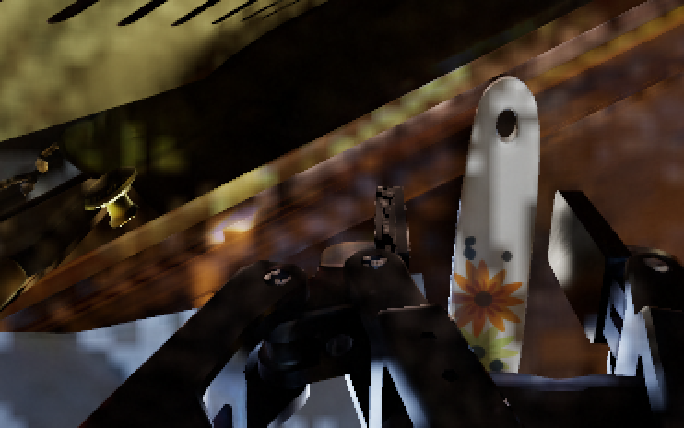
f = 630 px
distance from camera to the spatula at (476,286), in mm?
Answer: About 178 millimeters from the camera.
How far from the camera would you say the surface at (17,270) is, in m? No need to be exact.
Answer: The depth is 0.40 meters.
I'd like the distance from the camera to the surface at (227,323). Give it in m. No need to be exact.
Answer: That's 0.11 meters.
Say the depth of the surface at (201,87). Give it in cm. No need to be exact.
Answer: The camera is 49 centimeters from the surface at (201,87).
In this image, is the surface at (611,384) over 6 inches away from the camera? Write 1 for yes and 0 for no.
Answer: 0
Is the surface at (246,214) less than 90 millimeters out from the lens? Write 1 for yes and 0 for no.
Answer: 0
